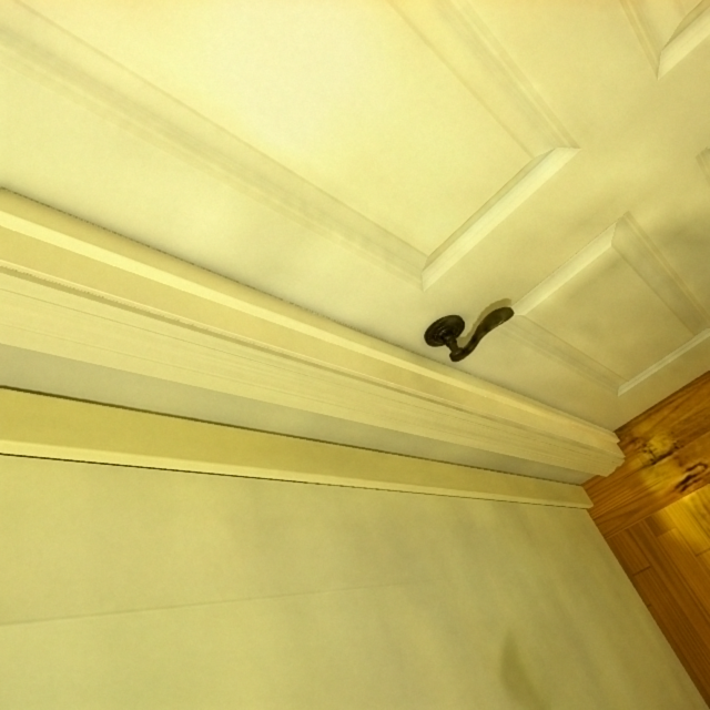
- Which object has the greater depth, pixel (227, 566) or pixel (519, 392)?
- Pixel (519, 392)
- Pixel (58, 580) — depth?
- 18.4 in
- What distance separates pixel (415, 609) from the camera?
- 30.0 in
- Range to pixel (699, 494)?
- 53.8 in
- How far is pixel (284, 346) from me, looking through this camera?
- 25.1 in
